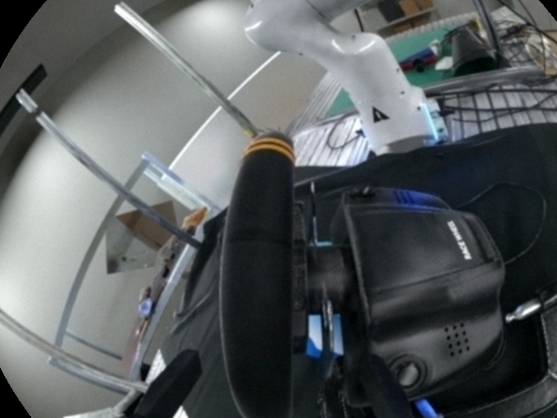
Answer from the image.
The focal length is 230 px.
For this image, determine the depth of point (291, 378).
8.5 centimeters
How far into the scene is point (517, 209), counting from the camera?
18.4 centimeters
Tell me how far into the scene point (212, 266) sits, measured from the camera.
69.9 centimeters
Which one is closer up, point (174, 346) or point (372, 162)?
point (372, 162)
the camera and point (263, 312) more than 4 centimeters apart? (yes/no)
yes
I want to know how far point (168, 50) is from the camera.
59.5 centimeters
